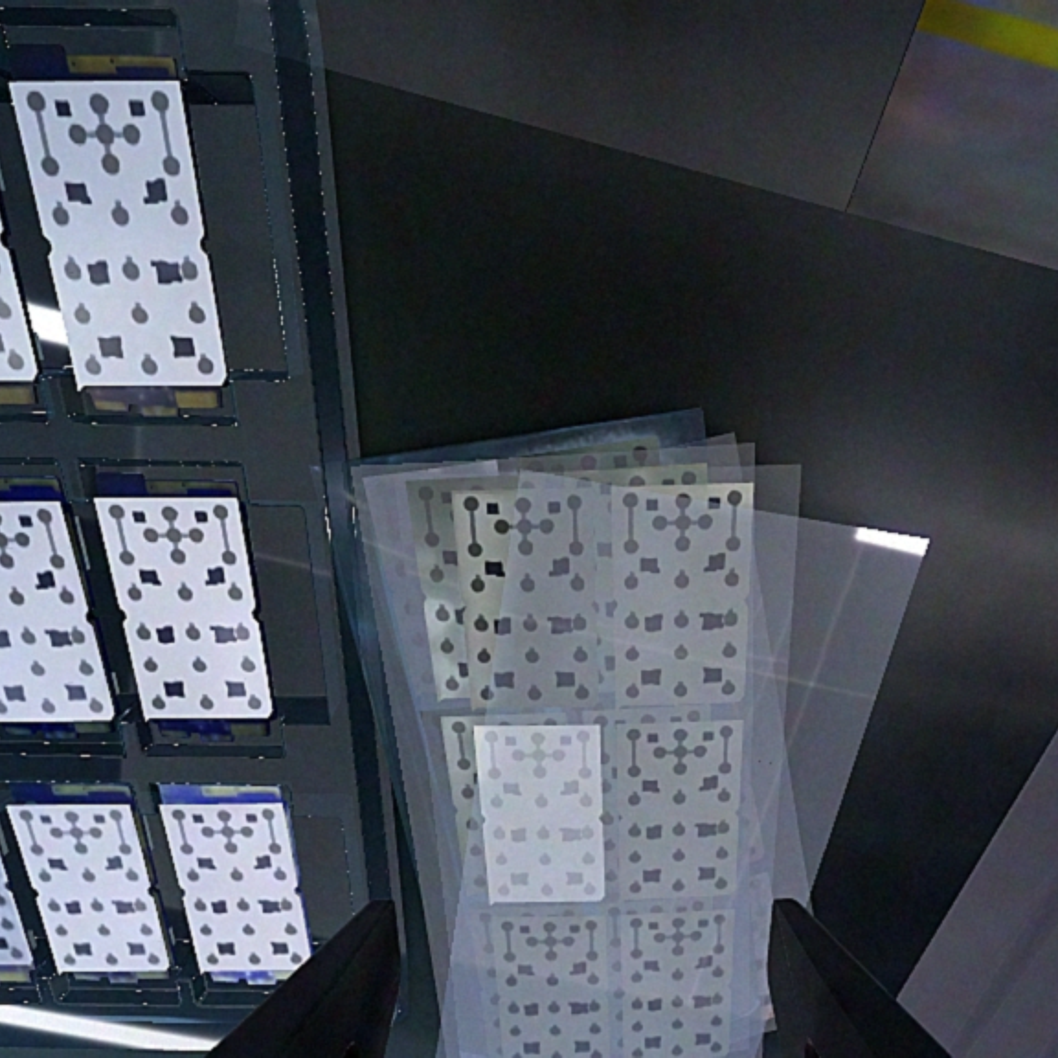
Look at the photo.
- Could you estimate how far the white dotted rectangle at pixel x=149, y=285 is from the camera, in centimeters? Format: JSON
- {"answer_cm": 16.7}
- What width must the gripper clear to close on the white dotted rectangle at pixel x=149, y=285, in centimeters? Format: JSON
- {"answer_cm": 4.3}
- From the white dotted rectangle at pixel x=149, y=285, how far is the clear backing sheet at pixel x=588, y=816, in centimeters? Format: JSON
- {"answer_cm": 21.3}
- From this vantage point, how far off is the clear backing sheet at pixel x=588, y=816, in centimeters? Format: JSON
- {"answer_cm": 20.9}
